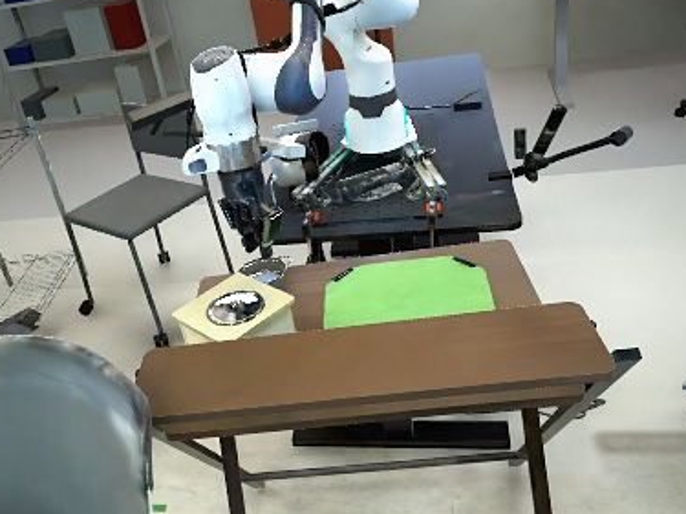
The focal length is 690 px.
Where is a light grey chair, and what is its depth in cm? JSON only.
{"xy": [8, 469], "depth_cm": 102.2}
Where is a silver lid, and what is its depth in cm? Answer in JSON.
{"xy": [244, 306], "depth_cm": 111.2}
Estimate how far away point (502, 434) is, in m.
1.804
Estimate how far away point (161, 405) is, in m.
0.921
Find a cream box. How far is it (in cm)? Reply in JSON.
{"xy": [273, 308], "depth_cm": 109.9}
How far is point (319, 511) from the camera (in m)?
1.737
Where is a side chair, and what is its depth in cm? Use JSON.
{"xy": [130, 218], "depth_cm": 241.3}
